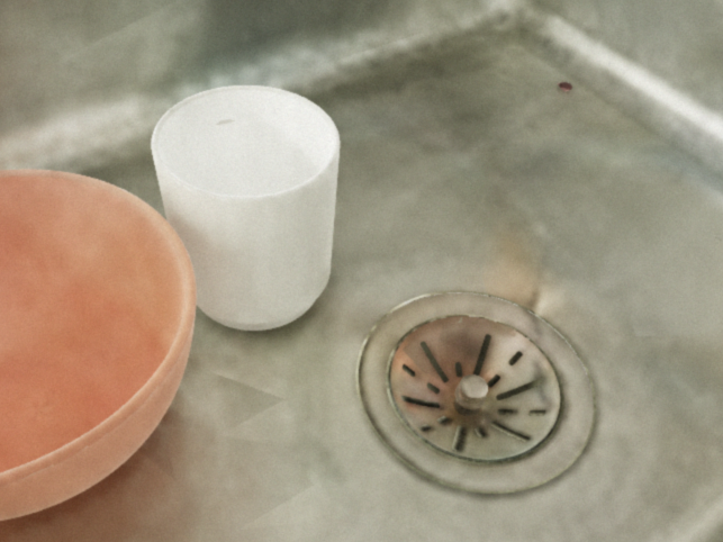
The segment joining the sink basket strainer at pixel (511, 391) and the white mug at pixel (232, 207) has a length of 0.172 m.
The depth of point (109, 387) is 0.303 m.
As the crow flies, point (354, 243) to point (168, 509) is 0.176 m.
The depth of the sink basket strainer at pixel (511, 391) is 0.348 m.
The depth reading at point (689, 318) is 0.366 m.
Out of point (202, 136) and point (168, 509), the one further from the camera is point (202, 136).
